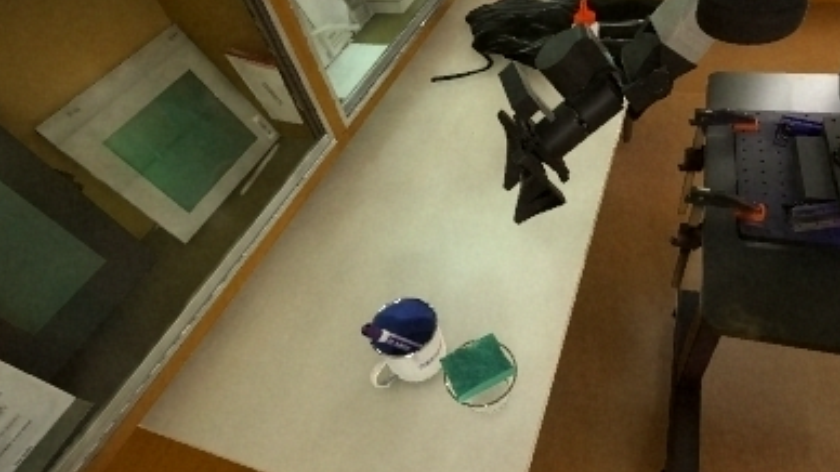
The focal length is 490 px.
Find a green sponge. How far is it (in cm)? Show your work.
Position in the image: (486, 358)
Endpoints: (449, 381), (503, 353)
Size in pixels = √((503 - 449)² + (381 - 353)²) = 61 px
True size ≈ 7.6 cm
Depth = focal length × true size / size in pixels = 490 × 7.6 / 61 = 61.0 cm
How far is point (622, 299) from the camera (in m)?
1.660
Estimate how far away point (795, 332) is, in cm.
61.4
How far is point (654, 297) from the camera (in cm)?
164.7
